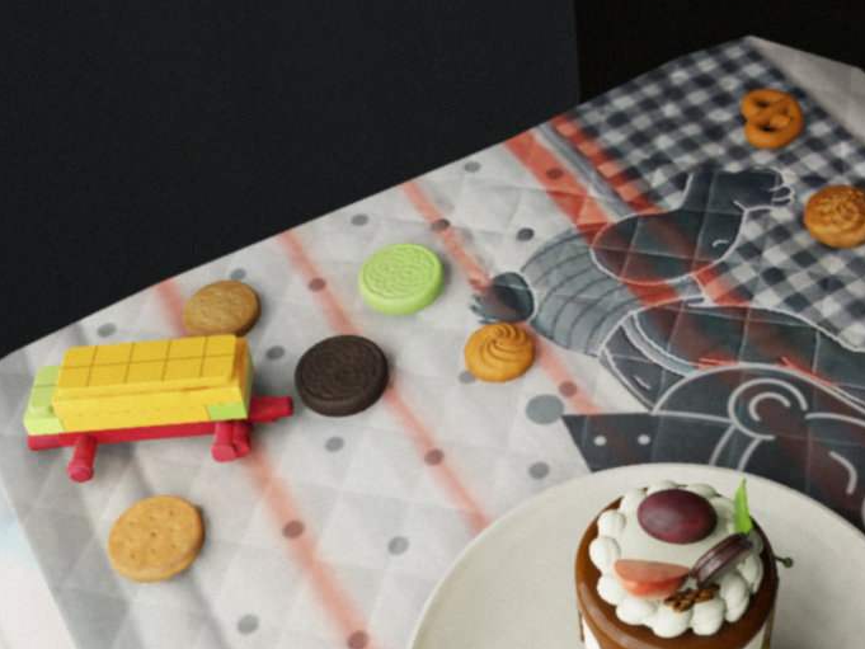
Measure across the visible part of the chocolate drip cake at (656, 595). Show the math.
True size ≈ 6.2 cm
Edges: (576, 598), (777, 592)
Apparent size = √((777 - 576)² + (598 - 592)²) = 201 px
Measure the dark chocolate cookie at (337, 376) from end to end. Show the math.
True size ≈ 4.3 cm
Edges: (296, 387), (388, 364)
Apparent size = √((388 - 296)² + (387 - 364)²) = 95 px
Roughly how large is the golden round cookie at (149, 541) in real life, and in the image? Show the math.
True size ≈ 4.0 cm
Edges: (110, 561), (201, 516)
Apparent size = √((201 - 110)² + (561 - 516)²) = 102 px
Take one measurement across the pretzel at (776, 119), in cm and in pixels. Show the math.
True size ≈ 2.9 cm
Edges: (748, 119), (804, 119)
Apparent size = 804 - 748 = 56 px
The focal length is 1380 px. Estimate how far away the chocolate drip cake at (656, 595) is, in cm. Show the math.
Depth = focal length · true size / apparent size = 1380 · 6.2 / 201 = 42.6 cm
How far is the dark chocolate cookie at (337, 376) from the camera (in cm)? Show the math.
Depth = focal length · true size / apparent size = 1380 · 4.3 / 95 = 62.5 cm
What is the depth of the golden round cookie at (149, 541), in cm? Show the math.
Depth = focal length · true size / apparent size = 1380 · 4.0 / 102 = 54.1 cm
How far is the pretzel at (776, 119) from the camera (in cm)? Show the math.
Depth = focal length · true size / apparent size = 1380 · 2.9 / 56 = 71.5 cm
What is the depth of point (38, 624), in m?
0.591
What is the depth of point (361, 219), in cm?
70.9
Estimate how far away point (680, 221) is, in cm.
69.0
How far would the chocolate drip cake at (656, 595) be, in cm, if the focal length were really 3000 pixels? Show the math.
Depth = focal length · true size / apparent size = 3000 · 6.2 / 201 = 92.5 cm
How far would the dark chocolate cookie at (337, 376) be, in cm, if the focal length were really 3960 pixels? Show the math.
Depth = focal length · true size / apparent size = 3960 · 4.3 / 95 = 179.2 cm
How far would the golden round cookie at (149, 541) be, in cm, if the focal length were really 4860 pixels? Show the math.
Depth = focal length · true size / apparent size = 4860 · 4.0 / 102 = 190.6 cm
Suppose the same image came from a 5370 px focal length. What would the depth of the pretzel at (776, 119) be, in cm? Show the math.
Depth = focal length · true size / apparent size = 5370 · 2.9 / 56 = 278.1 cm
